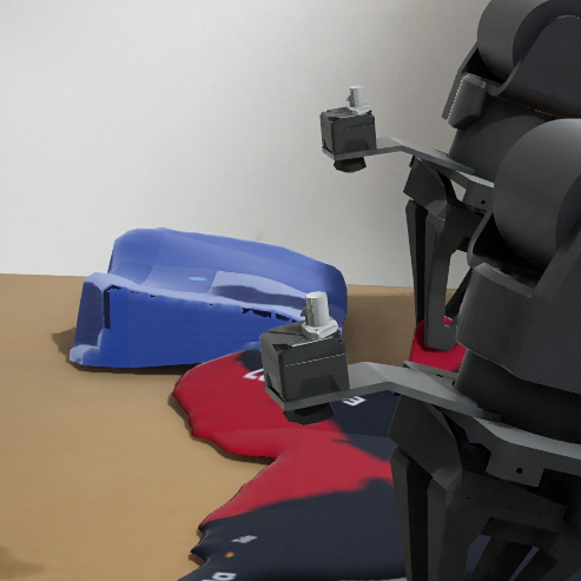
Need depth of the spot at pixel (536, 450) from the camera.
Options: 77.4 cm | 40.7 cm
77.4 cm
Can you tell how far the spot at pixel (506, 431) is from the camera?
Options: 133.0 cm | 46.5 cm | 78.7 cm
78.7 cm
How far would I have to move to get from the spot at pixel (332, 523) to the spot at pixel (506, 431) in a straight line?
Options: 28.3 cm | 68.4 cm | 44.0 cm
28.3 cm
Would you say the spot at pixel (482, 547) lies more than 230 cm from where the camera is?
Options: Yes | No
No
